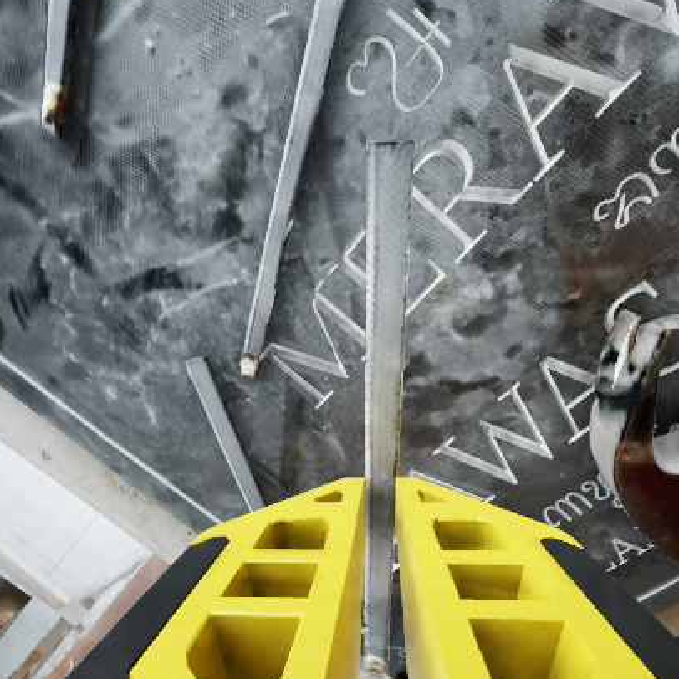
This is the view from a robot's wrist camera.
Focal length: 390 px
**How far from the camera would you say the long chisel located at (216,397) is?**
16.7 centimeters

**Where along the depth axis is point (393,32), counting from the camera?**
11.9 centimeters

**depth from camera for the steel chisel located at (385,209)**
7.1 centimeters

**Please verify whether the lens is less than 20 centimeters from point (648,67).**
yes

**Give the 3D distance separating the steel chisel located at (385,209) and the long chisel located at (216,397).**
12.3 centimeters

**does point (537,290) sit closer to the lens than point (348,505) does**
no

